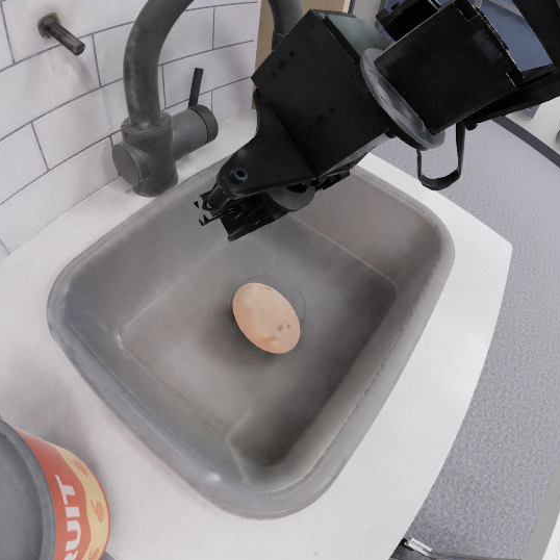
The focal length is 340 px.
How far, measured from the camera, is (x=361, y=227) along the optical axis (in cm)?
27.3

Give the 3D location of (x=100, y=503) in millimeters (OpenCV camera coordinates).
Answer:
(-69, 86, 96)

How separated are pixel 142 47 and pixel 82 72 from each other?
1.79 inches

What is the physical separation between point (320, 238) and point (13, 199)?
0.24m

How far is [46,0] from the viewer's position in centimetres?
9.8

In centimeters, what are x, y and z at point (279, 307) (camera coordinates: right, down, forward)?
(0.0, 1.7, 21.2)

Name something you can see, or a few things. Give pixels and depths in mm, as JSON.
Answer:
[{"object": "tap lever", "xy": [196, 85], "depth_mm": 211}]

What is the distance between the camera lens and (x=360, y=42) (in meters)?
0.09

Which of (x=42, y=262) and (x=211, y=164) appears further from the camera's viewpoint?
(x=211, y=164)

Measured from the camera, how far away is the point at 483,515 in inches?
24.73

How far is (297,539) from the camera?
111mm

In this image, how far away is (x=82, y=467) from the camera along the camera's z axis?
0.337 feet

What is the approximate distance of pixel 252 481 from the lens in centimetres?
13.8

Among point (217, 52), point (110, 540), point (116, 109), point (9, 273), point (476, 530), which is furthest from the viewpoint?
point (476, 530)

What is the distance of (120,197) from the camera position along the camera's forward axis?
0.21m

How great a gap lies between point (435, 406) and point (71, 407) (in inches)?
7.15

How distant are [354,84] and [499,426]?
1.06 metres

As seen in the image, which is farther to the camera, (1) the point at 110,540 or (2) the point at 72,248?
(2) the point at 72,248
